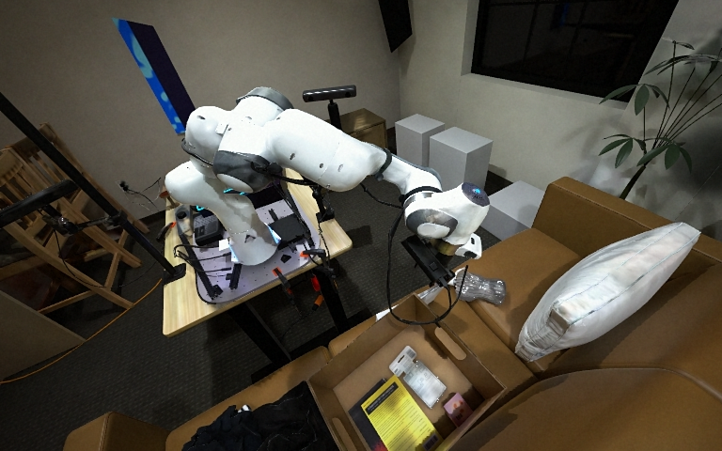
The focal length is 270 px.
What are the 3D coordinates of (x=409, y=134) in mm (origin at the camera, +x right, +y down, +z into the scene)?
(416, -779, 2320)

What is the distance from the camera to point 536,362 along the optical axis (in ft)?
3.059

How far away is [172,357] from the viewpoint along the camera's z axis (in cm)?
160.2

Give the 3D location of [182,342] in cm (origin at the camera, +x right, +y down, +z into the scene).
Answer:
(-109.9, 72.2, 166.6)

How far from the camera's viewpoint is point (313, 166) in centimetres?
47.3

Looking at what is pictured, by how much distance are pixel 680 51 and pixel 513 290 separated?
1.278 m

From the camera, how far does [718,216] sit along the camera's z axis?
1.261 m

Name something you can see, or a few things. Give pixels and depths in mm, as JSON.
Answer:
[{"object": "white pillow", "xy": [581, 321], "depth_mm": 651}, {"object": "yellow book", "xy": [399, 419], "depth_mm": 805}, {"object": "potted plant", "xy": [642, 97], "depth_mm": 1103}, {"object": "blister pack", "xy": [418, 369], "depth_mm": 893}]

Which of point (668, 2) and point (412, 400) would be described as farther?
point (668, 2)

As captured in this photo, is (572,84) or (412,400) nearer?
(412,400)

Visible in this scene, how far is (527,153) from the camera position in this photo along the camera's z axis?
1995 millimetres

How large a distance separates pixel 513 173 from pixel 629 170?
73.5cm

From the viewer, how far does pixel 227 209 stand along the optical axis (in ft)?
2.629

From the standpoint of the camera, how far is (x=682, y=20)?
1130mm

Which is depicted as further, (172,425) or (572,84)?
(572,84)

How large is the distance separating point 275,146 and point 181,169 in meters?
0.411

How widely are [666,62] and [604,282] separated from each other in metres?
1.046

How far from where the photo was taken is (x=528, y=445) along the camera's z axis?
0.531 meters
